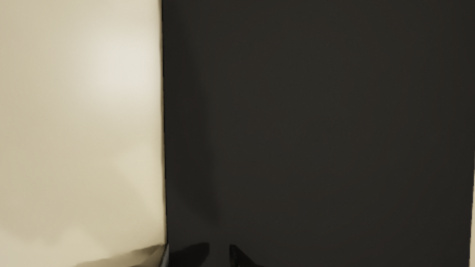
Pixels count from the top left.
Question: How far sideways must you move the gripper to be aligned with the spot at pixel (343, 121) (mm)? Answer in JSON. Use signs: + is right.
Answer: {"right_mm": 84}

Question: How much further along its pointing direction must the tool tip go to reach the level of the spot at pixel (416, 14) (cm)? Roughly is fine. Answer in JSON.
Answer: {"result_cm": 10}

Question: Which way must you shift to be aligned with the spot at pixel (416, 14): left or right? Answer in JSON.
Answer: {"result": "right"}

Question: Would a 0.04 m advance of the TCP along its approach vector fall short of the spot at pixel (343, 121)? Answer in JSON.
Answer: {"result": true}

